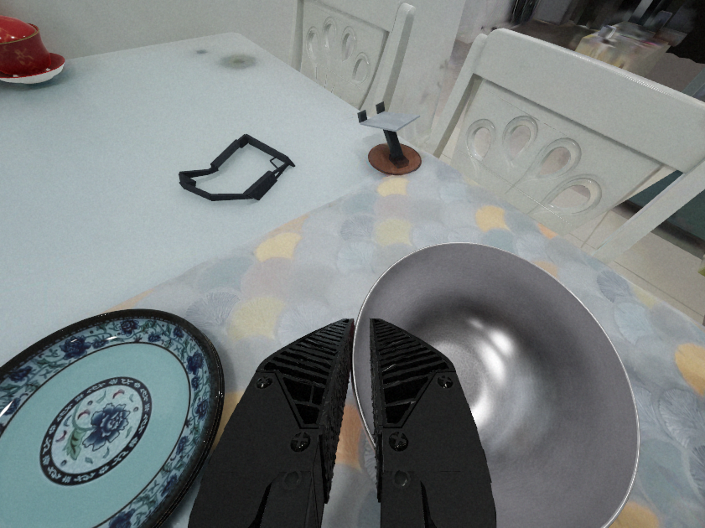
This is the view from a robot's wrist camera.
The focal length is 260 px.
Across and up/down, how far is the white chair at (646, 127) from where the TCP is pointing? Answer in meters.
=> right by 0.350m / up by 0.129m
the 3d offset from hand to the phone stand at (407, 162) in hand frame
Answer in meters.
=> right by 0.063m / up by 0.092m / forward by 0.344m
